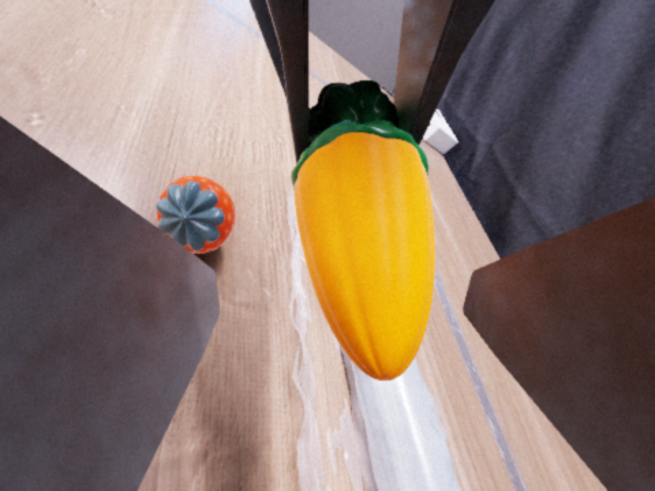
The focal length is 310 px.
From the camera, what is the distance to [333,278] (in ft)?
0.222

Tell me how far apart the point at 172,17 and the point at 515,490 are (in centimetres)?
57.3

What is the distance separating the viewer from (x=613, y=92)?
1.850 feet

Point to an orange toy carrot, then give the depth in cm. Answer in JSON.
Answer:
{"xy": [370, 307], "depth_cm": 6.3}

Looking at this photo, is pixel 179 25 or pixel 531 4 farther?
pixel 531 4

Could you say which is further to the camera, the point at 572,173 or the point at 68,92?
the point at 572,173

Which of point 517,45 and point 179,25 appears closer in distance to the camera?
point 179,25

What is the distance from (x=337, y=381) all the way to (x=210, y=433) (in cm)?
9.3

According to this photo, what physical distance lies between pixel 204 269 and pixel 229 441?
5.22 inches

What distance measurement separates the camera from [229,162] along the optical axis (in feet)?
0.877

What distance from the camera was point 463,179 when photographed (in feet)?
2.380

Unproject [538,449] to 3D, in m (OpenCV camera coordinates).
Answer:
(0.210, 0.206, 0.334)

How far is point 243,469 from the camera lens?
150 mm

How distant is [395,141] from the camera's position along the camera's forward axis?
8.1cm

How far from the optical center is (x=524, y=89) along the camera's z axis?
2.232ft

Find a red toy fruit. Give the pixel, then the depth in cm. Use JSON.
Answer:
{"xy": [204, 201], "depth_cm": 16.8}

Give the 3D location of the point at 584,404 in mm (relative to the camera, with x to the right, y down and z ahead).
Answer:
(36, 22, 47)

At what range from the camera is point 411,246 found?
6.8cm

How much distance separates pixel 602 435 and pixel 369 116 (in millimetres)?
87
